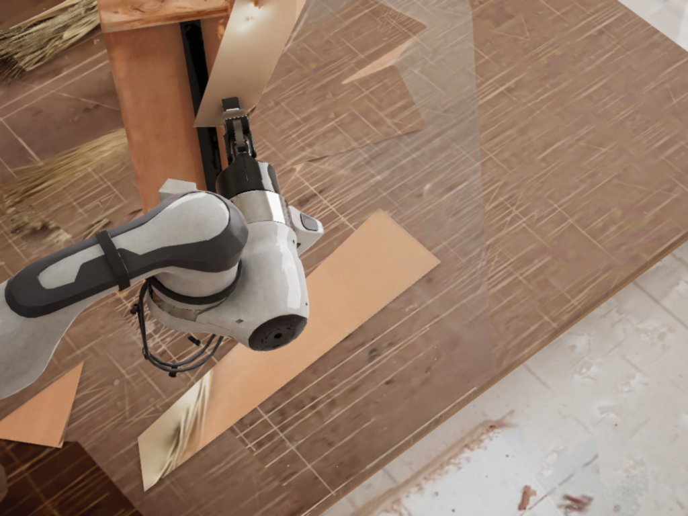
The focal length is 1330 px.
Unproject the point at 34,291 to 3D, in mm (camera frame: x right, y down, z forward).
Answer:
(-311, 33, 1331)

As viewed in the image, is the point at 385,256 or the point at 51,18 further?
the point at 51,18

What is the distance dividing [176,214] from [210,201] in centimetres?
4.0

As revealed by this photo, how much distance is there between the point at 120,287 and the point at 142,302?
0.118m

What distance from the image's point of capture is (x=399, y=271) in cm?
231.4

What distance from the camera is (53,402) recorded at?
7.096 feet

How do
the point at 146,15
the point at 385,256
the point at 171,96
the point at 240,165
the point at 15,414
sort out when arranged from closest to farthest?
1. the point at 240,165
2. the point at 146,15
3. the point at 171,96
4. the point at 15,414
5. the point at 385,256

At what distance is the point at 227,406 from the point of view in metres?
2.155

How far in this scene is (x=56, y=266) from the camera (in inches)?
53.08

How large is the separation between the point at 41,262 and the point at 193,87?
669mm

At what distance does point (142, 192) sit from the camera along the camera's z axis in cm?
214.5

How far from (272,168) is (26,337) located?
389mm

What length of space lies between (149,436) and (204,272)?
795 mm

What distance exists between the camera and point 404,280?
2.302 m

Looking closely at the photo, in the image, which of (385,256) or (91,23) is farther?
(91,23)

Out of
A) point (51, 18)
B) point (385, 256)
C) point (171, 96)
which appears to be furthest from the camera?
point (51, 18)

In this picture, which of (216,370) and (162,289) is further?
(216,370)

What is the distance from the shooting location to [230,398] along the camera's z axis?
2.164m

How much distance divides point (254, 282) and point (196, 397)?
0.746 meters

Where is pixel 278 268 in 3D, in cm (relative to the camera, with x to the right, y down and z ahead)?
(-7.3, 1.2, 147.0)

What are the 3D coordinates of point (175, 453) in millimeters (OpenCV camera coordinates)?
(-267, 311, 2104)

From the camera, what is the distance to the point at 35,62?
2.606 m

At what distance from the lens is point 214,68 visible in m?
1.706
